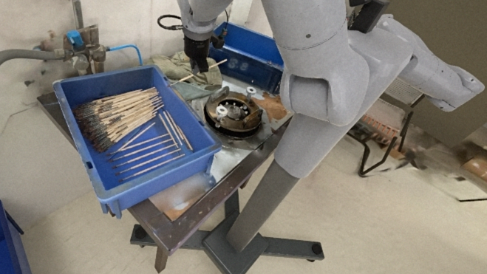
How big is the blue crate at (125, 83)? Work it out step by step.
Physical size ≈ 31.5 cm
Edge pixels: (79, 153), (192, 107)
Size in the image = √((192 − 79)² + (153 − 107)²) = 122 px
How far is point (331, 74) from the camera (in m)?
0.338
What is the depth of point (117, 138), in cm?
73.1
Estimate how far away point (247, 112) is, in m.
0.985
